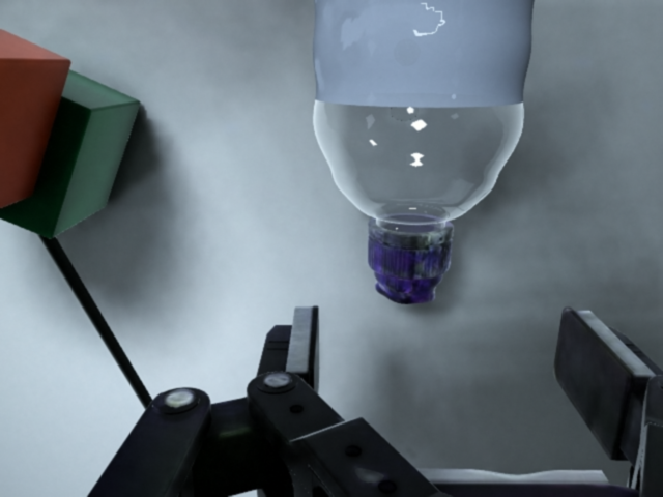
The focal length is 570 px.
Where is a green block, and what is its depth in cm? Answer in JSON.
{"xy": [78, 144], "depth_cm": 19.3}
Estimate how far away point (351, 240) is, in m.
0.255
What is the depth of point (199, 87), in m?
0.235
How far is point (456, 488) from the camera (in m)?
0.087
